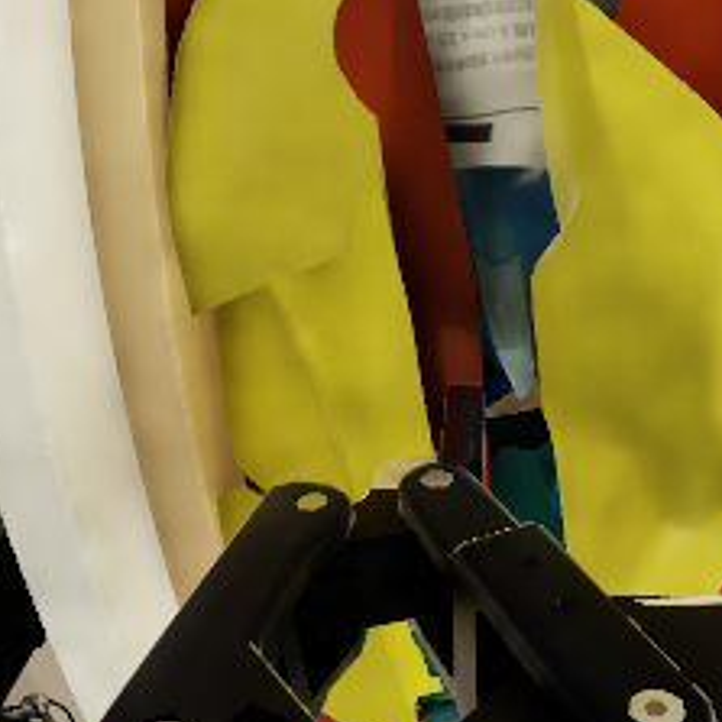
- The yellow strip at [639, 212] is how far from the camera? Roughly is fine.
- About 13 cm
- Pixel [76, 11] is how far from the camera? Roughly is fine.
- About 15 cm
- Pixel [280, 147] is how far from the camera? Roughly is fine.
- About 16 cm
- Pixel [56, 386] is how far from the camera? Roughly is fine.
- About 15 cm
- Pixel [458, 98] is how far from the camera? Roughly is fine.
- About 17 cm
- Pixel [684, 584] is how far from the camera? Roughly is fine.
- About 16 cm
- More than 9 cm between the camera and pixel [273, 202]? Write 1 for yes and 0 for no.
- 1
